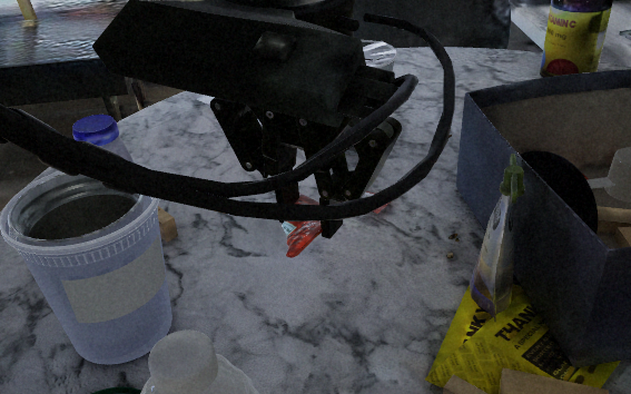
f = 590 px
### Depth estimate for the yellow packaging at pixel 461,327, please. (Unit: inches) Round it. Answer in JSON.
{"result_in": 20}

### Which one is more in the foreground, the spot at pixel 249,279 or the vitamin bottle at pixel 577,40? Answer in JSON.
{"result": "spot at pixel 249,279"}

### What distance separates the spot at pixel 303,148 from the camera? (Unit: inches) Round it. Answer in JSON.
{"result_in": 15}

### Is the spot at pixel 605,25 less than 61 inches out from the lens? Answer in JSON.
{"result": true}

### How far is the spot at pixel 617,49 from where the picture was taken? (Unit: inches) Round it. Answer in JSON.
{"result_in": 53}

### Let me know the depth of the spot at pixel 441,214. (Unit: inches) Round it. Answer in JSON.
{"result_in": 25}

